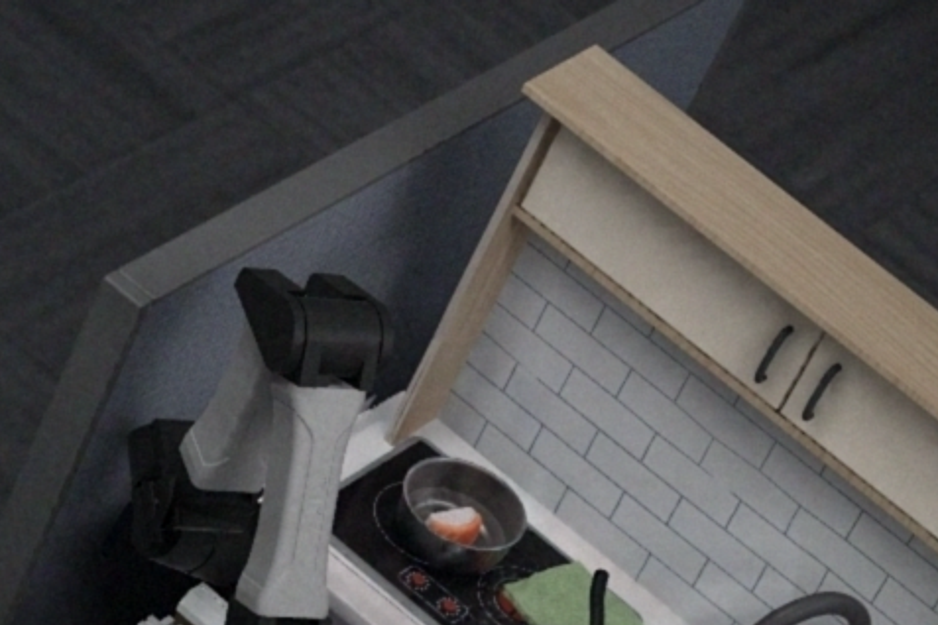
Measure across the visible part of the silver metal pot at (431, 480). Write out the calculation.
Actual size ≈ 11.7 cm
Opposite edges: (411, 468), (501, 558)
Size in the image = √((501 - 411)² + (558 - 468)²) = 127 px
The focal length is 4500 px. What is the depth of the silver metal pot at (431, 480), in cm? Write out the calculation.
Depth = focal length × actual size / size in the image = 4500 × 11.7 / 127 = 414.6 cm
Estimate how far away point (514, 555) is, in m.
4.093
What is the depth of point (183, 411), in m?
4.032
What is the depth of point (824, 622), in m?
4.031
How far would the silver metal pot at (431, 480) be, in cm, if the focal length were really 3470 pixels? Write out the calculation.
Depth = focal length × actual size / size in the image = 3470 × 11.7 / 127 = 319.7 cm
